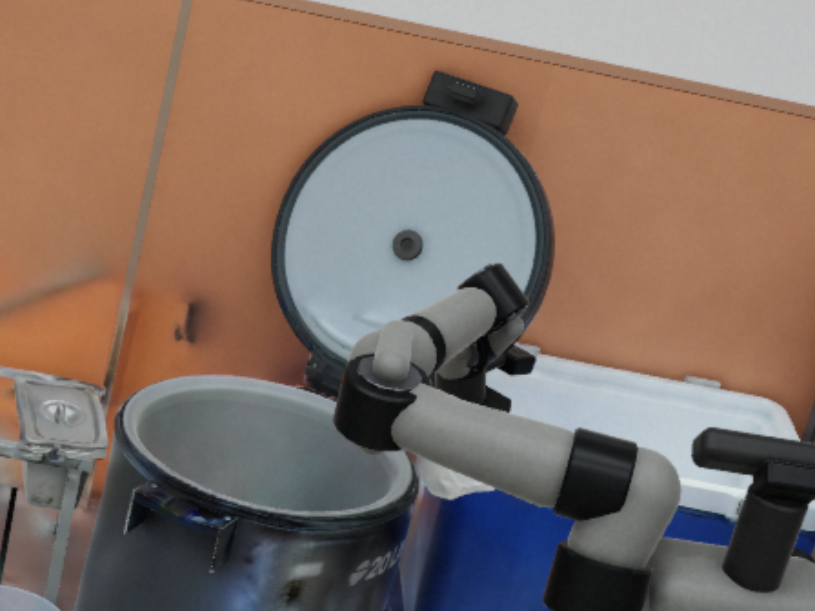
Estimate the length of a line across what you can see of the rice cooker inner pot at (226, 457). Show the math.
True size: about 35.7 cm
Opposite edges: (125, 410), (409, 481)
Size in pixels = sqrt((409 - 125)^2 + (481 - 410)^2) = 293 px
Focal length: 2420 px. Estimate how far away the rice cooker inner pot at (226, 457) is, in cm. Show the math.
Depth = focal length * true size / size in pixels = 2420 * 35.7 / 293 = 294.9 cm
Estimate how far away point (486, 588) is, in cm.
311.0
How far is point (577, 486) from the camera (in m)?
2.291
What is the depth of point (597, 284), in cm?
329.0
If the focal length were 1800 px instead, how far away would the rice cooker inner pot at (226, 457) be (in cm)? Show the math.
Depth = focal length * true size / size in pixels = 1800 * 35.7 / 293 = 219.3 cm
